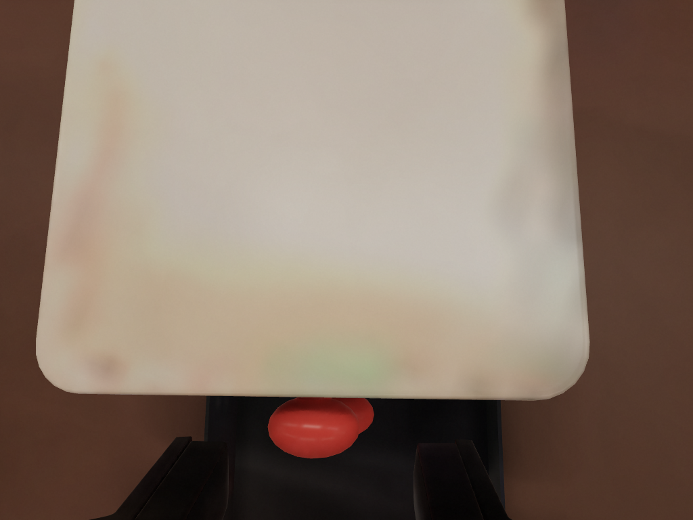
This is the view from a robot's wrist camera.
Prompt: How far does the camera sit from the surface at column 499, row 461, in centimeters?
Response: 22.3

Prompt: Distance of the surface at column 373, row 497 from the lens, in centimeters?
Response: 26.2

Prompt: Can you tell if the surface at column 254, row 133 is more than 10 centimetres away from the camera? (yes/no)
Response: yes

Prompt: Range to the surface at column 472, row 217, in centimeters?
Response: 13.6

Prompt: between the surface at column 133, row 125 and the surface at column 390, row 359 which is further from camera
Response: surface at column 133, row 125

